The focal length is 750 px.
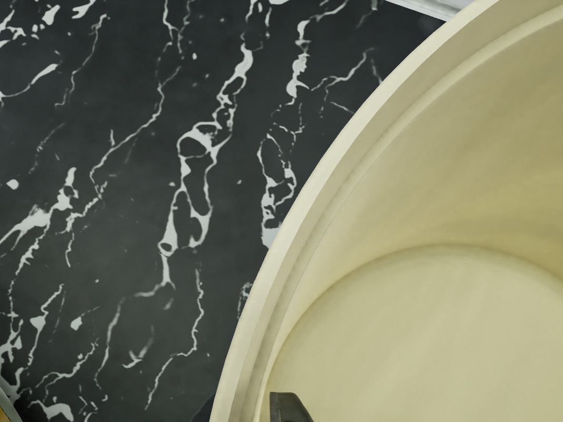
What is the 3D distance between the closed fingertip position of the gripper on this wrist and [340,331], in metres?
0.22

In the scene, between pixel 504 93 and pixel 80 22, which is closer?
pixel 504 93

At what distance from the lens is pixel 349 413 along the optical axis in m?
0.35

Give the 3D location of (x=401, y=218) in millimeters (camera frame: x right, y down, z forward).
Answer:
(46, 3, 285)

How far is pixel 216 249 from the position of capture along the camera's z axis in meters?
0.43

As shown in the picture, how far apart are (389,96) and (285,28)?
1.196ft

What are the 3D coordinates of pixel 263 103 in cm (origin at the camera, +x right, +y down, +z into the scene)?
(-1.1, -6.6, 45.8)

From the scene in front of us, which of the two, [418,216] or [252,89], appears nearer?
[418,216]

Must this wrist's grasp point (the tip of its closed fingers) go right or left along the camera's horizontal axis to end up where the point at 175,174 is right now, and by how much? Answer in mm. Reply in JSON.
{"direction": "left", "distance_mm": 58}

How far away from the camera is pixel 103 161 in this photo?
44.3 cm

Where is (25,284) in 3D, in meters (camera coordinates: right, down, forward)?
(-0.146, 0.042, 0.422)

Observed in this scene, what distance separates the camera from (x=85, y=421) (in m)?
0.41

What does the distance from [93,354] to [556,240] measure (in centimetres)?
25.1

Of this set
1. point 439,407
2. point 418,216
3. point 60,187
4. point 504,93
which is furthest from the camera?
point 60,187

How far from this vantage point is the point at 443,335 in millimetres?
365

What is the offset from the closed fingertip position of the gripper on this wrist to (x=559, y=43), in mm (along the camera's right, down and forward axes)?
(64, -68, 20)

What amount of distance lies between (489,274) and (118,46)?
25.9cm

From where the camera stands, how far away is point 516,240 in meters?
0.35

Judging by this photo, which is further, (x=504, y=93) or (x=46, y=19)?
(x=46, y=19)

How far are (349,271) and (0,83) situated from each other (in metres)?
0.25

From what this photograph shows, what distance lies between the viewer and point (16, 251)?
42.6 centimetres

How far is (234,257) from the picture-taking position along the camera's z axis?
0.43 meters

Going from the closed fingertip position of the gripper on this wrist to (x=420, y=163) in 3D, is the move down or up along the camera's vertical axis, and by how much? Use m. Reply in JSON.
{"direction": "up", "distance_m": 0.044}

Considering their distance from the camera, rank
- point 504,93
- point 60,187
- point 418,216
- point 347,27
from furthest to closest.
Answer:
point 347,27 → point 60,187 → point 418,216 → point 504,93

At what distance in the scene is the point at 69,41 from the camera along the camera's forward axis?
0.46 m

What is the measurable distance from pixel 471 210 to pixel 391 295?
75 millimetres

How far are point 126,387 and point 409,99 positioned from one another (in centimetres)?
32.1
